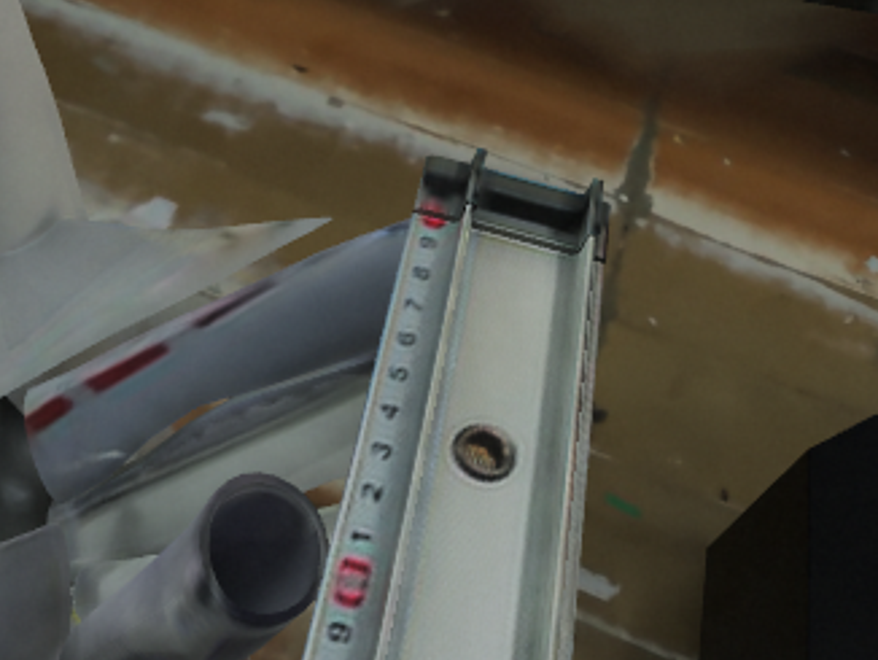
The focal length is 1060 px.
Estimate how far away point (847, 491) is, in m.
0.882
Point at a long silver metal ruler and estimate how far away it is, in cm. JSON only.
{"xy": [453, 418], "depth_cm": 23.2}
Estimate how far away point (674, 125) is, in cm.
153.5
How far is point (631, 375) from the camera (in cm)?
124.3
